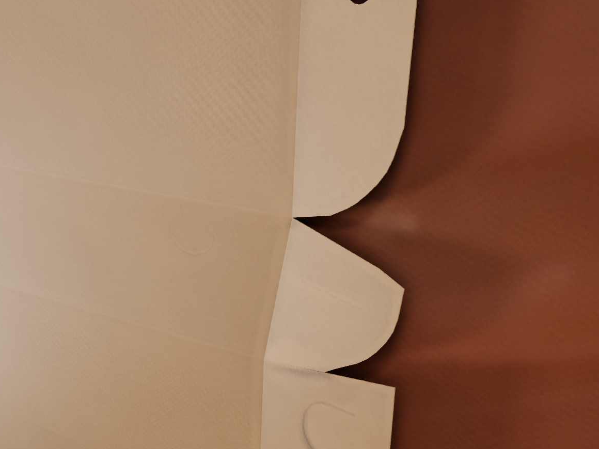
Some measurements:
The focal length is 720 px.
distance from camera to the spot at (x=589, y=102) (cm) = 17.0
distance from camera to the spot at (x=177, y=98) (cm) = 22.4
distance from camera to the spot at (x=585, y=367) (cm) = 18.3
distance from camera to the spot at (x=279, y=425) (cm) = 23.0
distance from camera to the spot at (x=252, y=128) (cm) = 21.4
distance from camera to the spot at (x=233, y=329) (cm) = 23.3
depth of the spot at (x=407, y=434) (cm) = 21.2
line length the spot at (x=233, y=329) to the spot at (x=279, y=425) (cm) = 3.4
